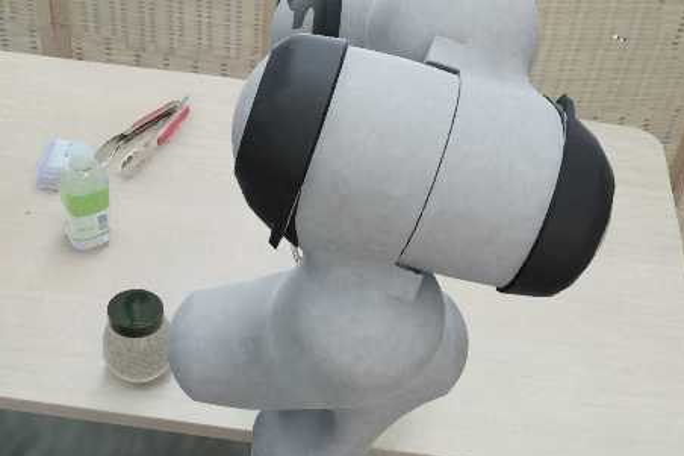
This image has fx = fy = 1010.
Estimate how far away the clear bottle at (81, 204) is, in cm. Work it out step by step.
Physical span ~ 6.6 cm
Endpoints: (60, 206), (110, 202)
Apparent span = sqrt((110 - 60)**2 + (206 - 202)**2) = 50 px
Depth = focal length * physical span / apparent span = 1010 * 6.6 / 50 = 133.3 cm
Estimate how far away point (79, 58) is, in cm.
232.0
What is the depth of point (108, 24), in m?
2.255
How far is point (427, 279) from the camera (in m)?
0.598
